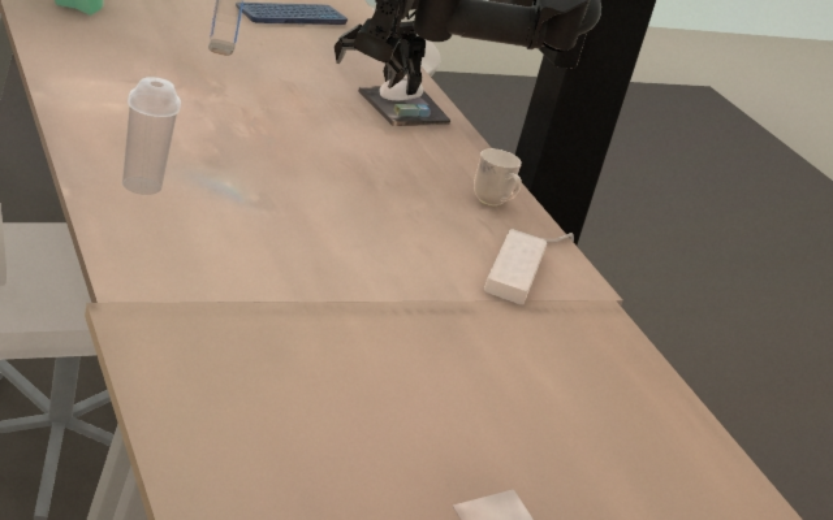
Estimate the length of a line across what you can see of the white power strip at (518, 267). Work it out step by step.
Physical size: about 8.0 cm
Endpoints: (496, 258), (535, 274)
Size in the image = sqrt((535 - 496)^2 + (274 - 258)^2) = 42 px
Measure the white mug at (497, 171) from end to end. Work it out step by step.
Physical size: about 12.1 cm
Endpoints: (496, 205), (498, 149)
Size in the image = sqrt((498 - 496)^2 + (205 - 149)^2) = 56 px
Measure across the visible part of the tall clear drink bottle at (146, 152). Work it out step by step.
Physical size: about 7.8 cm
Endpoints: (125, 149), (167, 156)
Size in the image = sqrt((167 - 125)^2 + (156 - 149)^2) = 43 px
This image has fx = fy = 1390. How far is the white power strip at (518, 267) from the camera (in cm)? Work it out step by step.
Distance from the camera = focal length * physical size / size in the image = 1390 * 8.0 / 42 = 264.8 cm
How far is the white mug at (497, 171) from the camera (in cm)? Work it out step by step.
Distance from the camera = focal length * physical size / size in the image = 1390 * 12.1 / 56 = 300.3 cm
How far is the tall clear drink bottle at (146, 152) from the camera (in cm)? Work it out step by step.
Distance from the camera = focal length * physical size / size in the image = 1390 * 7.8 / 43 = 252.1 cm
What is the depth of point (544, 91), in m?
3.381
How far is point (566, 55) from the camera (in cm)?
322.5
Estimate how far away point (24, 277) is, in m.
2.791
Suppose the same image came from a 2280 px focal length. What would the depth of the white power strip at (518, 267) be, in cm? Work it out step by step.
Distance from the camera = focal length * physical size / size in the image = 2280 * 8.0 / 42 = 434.3 cm
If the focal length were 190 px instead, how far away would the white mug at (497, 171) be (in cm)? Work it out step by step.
Distance from the camera = focal length * physical size / size in the image = 190 * 12.1 / 56 = 41.1 cm
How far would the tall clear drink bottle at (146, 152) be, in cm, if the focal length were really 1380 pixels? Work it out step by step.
Distance from the camera = focal length * physical size / size in the image = 1380 * 7.8 / 43 = 250.3 cm
